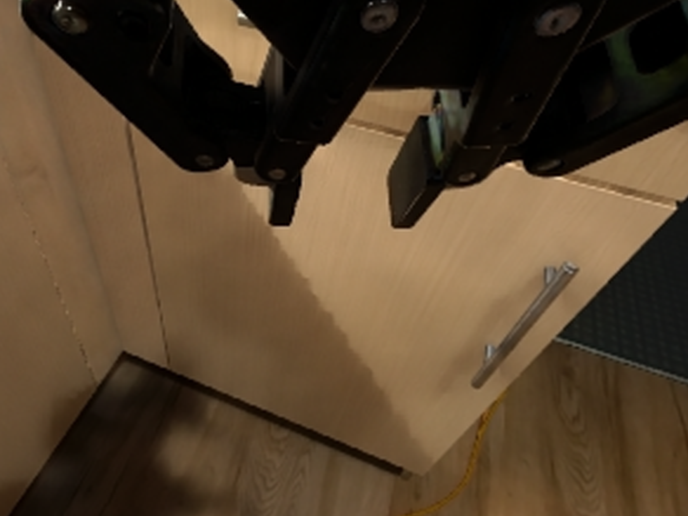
From the lens, the point at (262, 340) is about 0.678 m away.
The real-world distance between the point at (420, 295) and the point at (262, 340) is approximately 0.257 m.
The actual distance between the point at (630, 474) and the point at (366, 34) is close to 1.160 m.
From the camera's viewpoint, the farther of the point at (378, 187) and the point at (366, 34) is the point at (378, 187).
From the viewpoint of this photo, the point at (48, 328) is 0.584 m away.
Between the point at (585, 323) and the point at (378, 187), the distance is 0.982 m.
